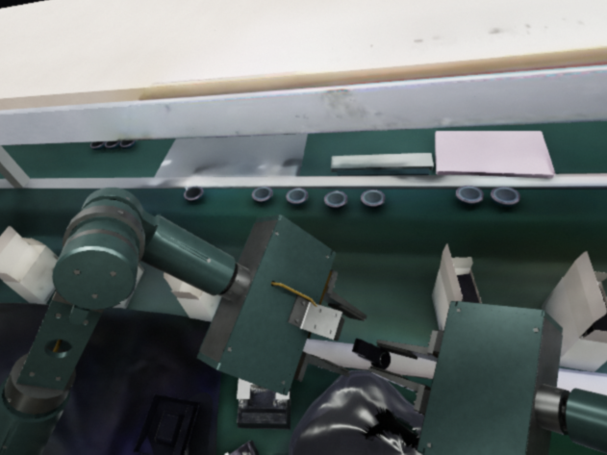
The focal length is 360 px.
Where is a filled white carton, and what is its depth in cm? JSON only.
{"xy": [572, 298], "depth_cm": 52.3}
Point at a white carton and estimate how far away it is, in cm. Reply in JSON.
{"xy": [449, 290], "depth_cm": 54.8}
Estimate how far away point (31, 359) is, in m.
0.266
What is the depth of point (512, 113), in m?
0.292
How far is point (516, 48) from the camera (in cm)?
27.2
